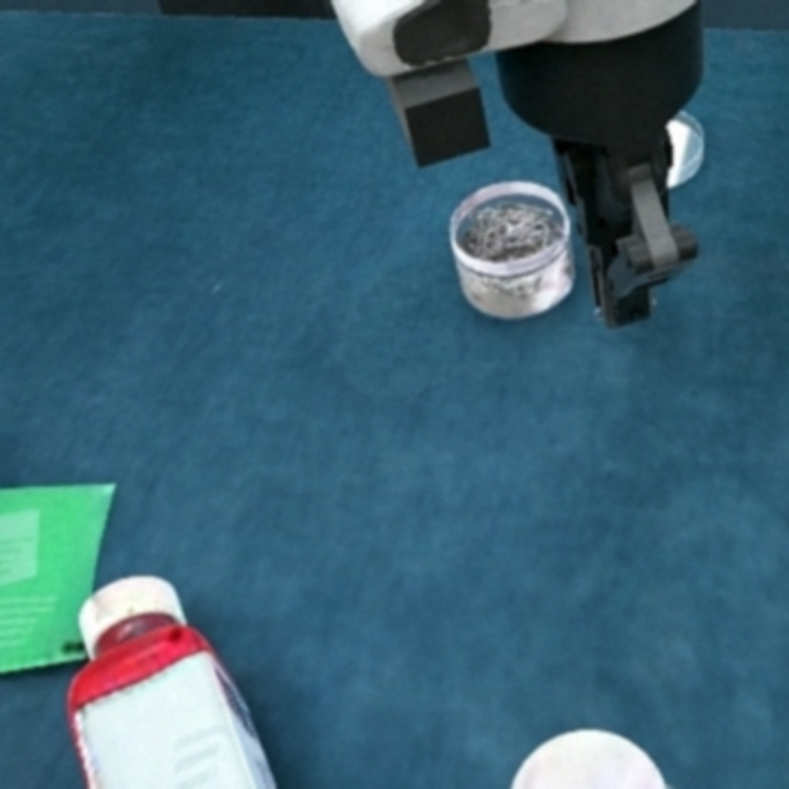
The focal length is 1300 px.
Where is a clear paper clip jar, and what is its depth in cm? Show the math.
Pixel: (502, 292)
Edges: (503, 182), (522, 317)
Size in the image = √((522 − 503)² + (317 − 182)²) = 136 px
Actual size ≈ 7.0 cm
Depth = focal length × actual size ÷ size in the image = 1300 × 7.0 ÷ 136 = 66.9 cm
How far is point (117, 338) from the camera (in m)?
0.683
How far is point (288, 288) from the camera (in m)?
0.688
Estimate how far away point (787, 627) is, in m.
0.526
